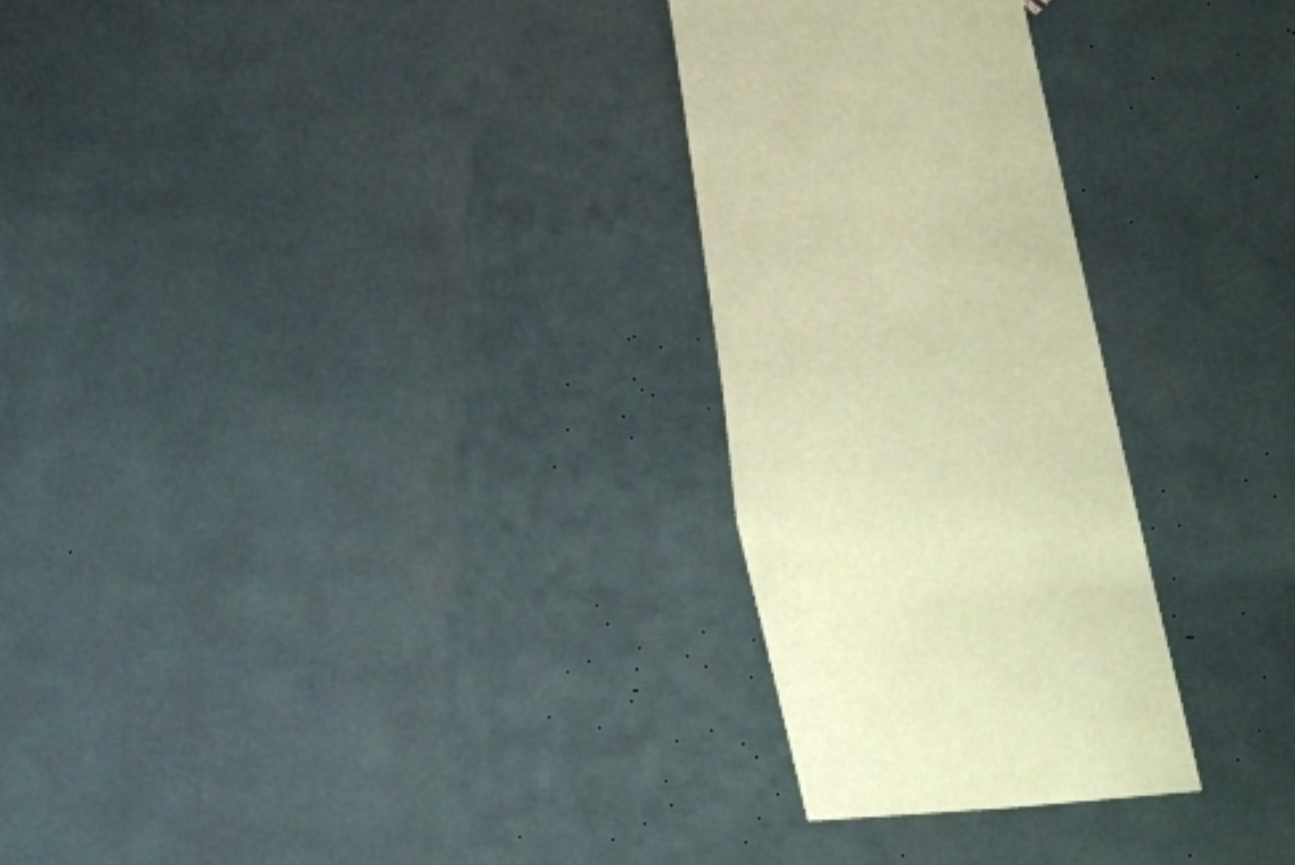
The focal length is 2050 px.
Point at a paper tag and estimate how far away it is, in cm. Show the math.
Position in the image: (884, 608)
Edge pixels: (718, 353), (1089, 305)
Apparent size = sqrt((1089 - 718)^2 + (353 - 305)^2) = 374 px
Actual size ≈ 6.9 cm
Distance from the camera = focal length * actual size / apparent size = 2050 * 6.9 / 374 = 37.8 cm
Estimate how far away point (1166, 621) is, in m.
0.347
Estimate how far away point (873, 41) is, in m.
0.395
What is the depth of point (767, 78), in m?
0.392
